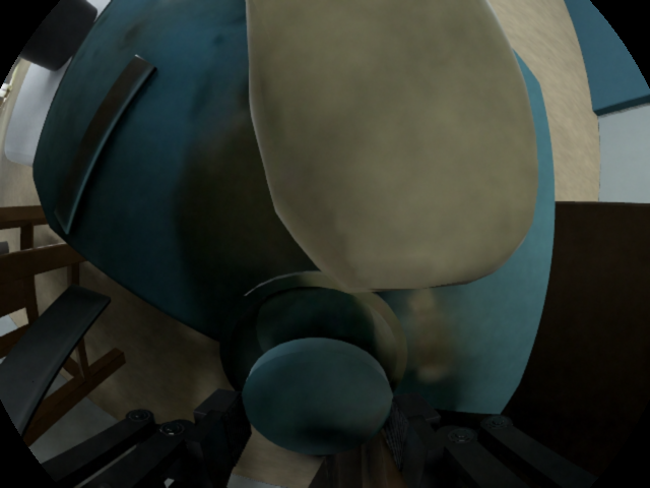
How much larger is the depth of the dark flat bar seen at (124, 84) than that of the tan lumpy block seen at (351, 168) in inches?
around 2.1 inches
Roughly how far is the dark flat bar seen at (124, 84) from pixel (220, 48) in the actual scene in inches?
around 2.5 inches
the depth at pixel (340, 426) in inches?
around 2.3 inches
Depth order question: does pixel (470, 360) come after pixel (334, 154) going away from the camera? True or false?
true
